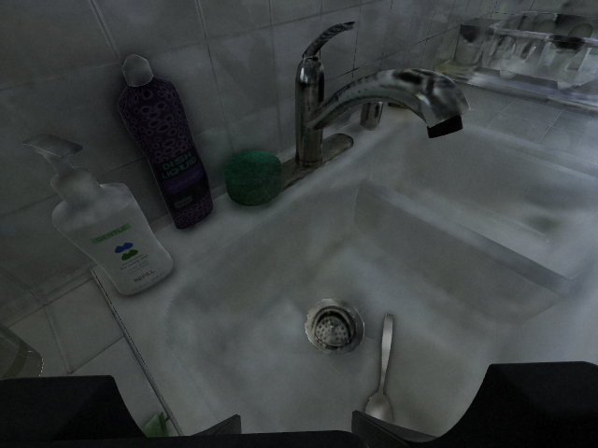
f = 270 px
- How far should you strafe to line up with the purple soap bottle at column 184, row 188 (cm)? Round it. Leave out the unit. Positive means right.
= -15
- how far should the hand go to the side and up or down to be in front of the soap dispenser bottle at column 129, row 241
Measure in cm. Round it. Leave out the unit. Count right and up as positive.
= [-18, 3]
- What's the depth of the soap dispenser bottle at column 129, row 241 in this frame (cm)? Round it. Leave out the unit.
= 30
